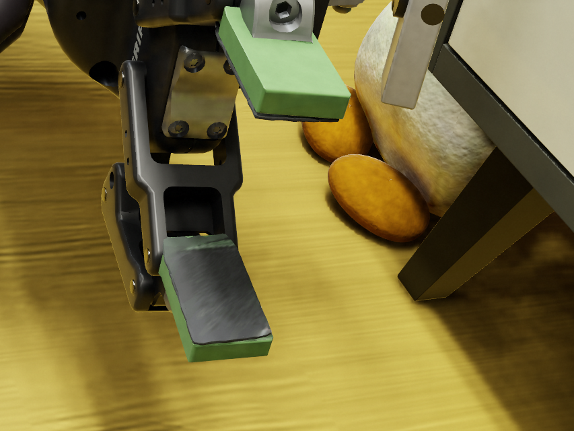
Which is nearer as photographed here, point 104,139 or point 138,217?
point 138,217

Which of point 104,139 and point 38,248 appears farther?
point 104,139

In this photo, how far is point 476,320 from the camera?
609 millimetres

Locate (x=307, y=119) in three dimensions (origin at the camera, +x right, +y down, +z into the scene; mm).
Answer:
(5, -23, 310)

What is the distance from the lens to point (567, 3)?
1.533 ft

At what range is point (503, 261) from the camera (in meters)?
0.654

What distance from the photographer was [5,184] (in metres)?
0.602

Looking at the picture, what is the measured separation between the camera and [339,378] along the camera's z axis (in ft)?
1.811

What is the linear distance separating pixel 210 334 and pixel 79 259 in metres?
0.234

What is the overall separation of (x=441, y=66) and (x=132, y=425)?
0.640 feet

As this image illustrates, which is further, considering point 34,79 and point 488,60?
point 34,79

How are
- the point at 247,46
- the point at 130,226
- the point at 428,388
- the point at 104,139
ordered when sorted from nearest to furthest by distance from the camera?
the point at 247,46 < the point at 130,226 < the point at 428,388 < the point at 104,139

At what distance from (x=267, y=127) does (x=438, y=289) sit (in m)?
0.151

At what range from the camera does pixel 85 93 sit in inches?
26.85

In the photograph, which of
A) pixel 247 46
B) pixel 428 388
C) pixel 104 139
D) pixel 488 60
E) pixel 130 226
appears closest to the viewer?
pixel 247 46

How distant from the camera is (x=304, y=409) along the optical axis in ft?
1.744

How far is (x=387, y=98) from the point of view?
0.476 m

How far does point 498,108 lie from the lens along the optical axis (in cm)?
50.8

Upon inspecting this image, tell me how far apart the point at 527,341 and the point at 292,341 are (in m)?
0.119

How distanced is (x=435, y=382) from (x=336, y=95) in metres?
0.283

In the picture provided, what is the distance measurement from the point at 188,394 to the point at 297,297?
88mm

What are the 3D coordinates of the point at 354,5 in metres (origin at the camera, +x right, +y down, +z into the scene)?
(0.025, -0.076, 0.465)

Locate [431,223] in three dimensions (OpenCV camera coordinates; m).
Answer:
(0.075, 0.004, 0.665)
